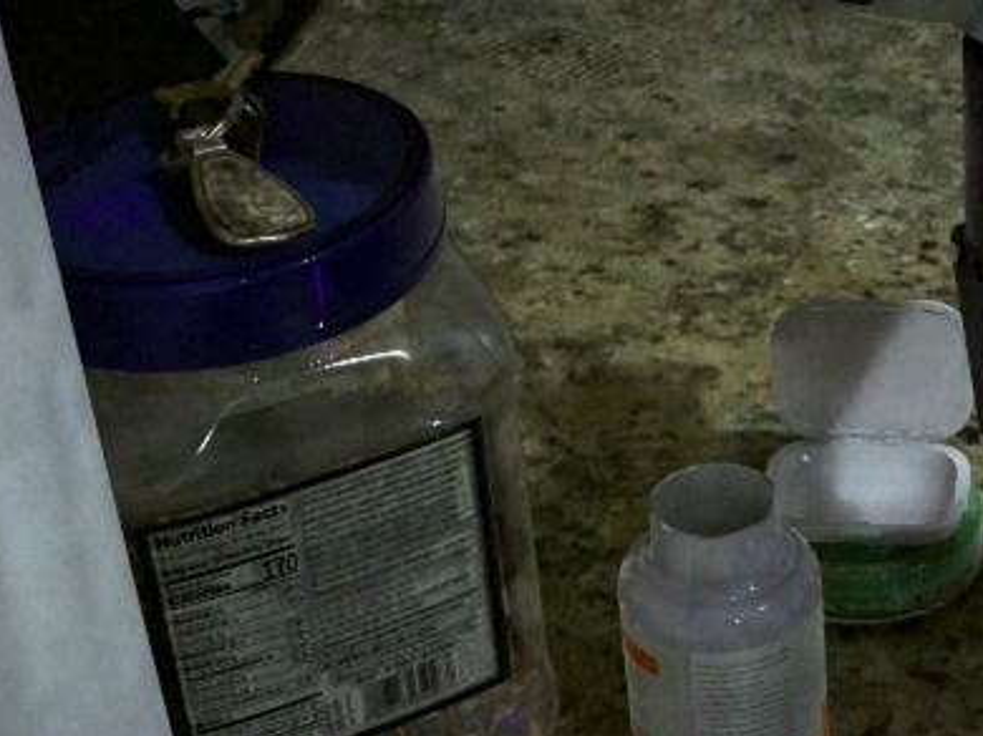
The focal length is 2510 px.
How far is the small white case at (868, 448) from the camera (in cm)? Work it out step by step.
Physical span ≈ 7.3 cm
Endpoints: (866, 544), (873, 300)
Span in pixels = √((873 - 866)² + (544 - 300)²) = 244 px
Depth = focal length × physical span / span in pixels = 2510 × 7.3 / 244 = 75.1 cm
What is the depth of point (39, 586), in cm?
46.2
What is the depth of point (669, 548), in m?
0.599
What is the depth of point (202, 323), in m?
0.573
